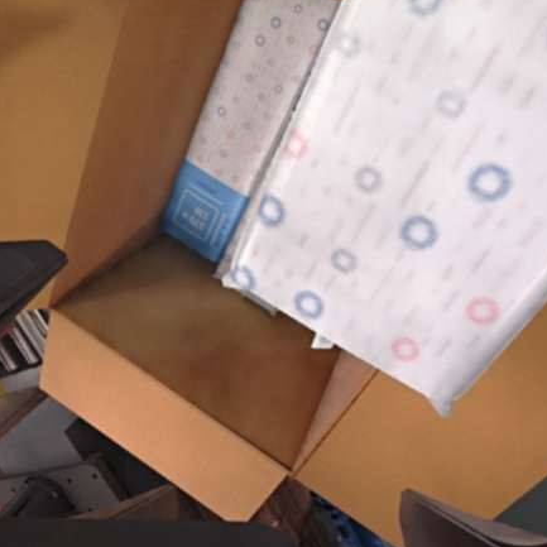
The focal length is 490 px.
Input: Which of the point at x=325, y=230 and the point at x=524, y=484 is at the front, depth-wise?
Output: The point at x=325, y=230.
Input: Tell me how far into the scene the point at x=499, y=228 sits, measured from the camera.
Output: Approx. 0.120 m.
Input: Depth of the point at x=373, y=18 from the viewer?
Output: Approx. 0.109 m.
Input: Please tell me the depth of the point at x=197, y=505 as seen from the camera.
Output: Approx. 1.069 m.
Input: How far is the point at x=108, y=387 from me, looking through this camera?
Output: Approx. 0.464 m.
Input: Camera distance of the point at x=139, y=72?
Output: Approx. 0.343 m.
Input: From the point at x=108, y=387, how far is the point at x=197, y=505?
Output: Approx. 0.713 m.
